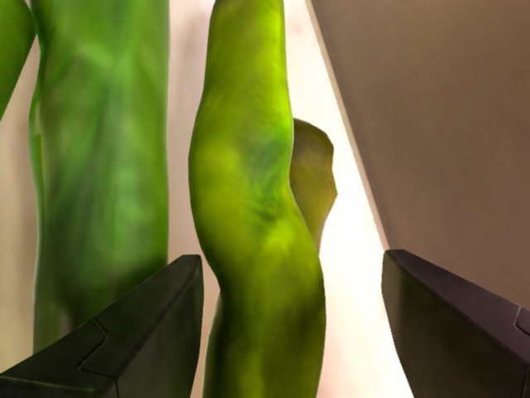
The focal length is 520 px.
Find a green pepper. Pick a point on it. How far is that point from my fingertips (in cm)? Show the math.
Where the fingertips would meet: pixel (292, 275), depth ≈ 11.4 cm
Green pepper: pixel (270, 235), depth ≈ 11.2 cm
Ahead = object depth − fingertip depth = 11.2 − 11.4 = -0.2 cm
Right of the fingertips ≈ -0.5 cm
Down from the fingertips ≈ -0.9 cm
Straight-line distance = √(ahead² + right² + down²) = √((-0.2)² + (-0.5)² + (-0.9)²) = 1.0 cm
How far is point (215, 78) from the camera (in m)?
0.127
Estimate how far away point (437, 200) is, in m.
0.151
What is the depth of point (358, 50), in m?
0.166
